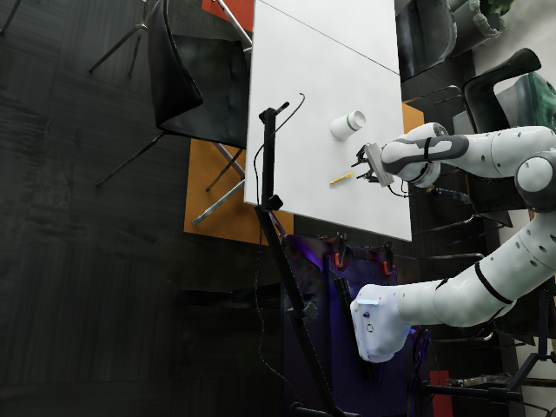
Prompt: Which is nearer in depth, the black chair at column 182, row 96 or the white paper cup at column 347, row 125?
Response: the black chair

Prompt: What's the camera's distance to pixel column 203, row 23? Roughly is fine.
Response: 2.3 meters

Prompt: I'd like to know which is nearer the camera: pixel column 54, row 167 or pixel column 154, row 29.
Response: pixel column 154, row 29

